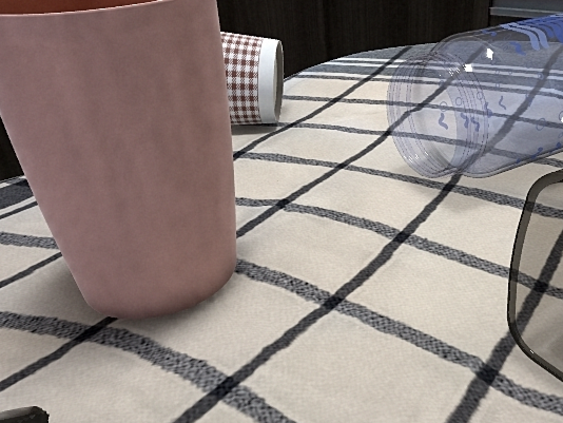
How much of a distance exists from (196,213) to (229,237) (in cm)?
2.5

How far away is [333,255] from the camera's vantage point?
0.773ft

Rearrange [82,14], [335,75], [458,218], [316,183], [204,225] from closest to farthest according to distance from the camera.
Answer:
1. [82,14]
2. [204,225]
3. [458,218]
4. [316,183]
5. [335,75]

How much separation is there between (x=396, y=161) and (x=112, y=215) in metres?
0.173

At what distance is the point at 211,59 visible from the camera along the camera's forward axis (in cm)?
18.1

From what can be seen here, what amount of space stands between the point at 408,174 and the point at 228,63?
12.7 cm

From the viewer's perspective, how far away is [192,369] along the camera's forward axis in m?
0.185

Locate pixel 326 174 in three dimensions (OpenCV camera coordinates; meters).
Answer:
(0.024, -0.019, 0.300)

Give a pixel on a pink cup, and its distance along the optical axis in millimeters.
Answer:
[132, 205], 182 millimeters

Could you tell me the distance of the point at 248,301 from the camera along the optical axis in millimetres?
213

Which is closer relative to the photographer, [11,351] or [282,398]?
[282,398]

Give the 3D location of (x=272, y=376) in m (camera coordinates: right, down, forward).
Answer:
(-0.002, 0.050, 0.178)

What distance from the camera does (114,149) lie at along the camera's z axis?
0.172 metres

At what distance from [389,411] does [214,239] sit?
0.275ft

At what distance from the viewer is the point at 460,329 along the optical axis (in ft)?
0.623

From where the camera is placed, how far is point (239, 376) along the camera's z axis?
17.9cm

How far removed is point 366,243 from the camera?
0.793ft

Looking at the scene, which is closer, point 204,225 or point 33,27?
point 33,27
